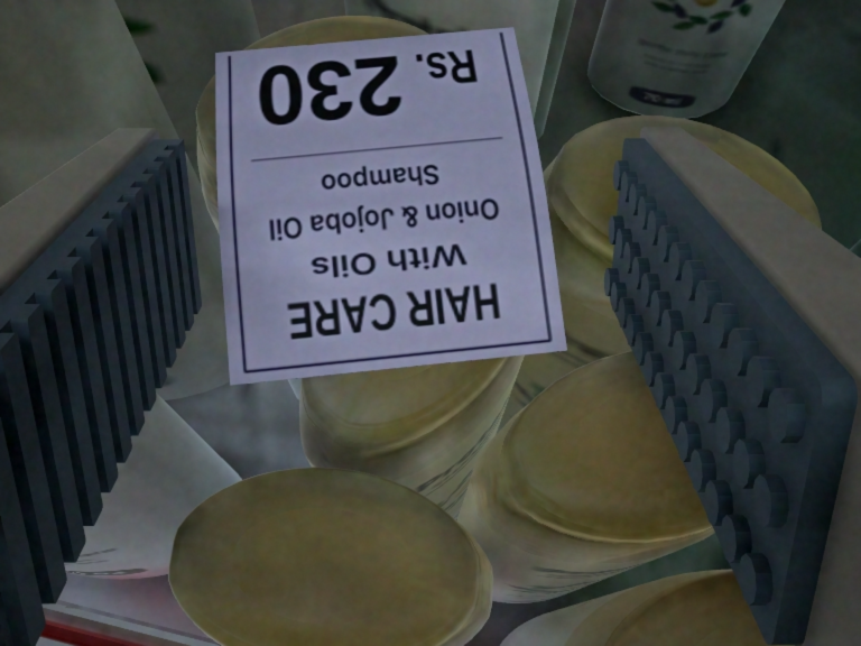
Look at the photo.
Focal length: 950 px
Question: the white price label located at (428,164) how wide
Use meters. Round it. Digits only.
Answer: 0.04

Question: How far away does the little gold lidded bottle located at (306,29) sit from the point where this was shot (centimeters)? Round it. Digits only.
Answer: 13

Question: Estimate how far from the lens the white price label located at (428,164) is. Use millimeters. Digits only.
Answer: 121

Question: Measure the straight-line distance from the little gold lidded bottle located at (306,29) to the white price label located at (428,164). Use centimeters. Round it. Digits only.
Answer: 3

